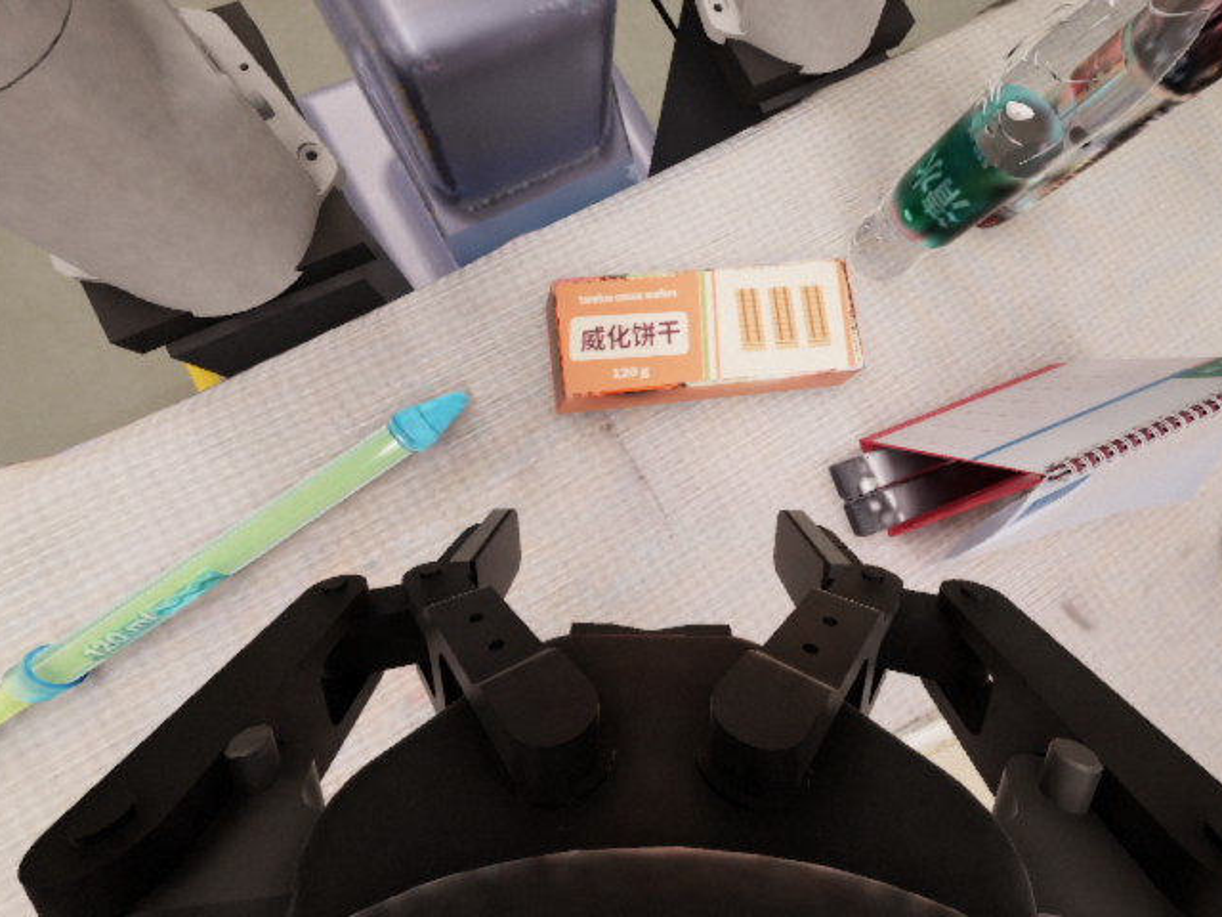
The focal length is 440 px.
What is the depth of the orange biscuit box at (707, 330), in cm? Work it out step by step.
Physical span ≈ 23.0 cm
Endpoints: (548, 347), (856, 316)
Apparent span = √((856 - 548)² + (347 - 316)²) = 310 px
Distance from the camera = focal length · physical span / apparent span = 440 · 23.0 / 310 = 32.6 cm
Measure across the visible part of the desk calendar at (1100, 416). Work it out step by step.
Physical span ≈ 11.8 cm
Endpoints: (1085, 361), (1126, 511)
Apparent span = √((1126 - 1085)² + (511 - 361)²) = 156 px
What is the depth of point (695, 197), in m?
0.362
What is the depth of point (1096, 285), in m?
0.398
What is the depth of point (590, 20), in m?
0.366
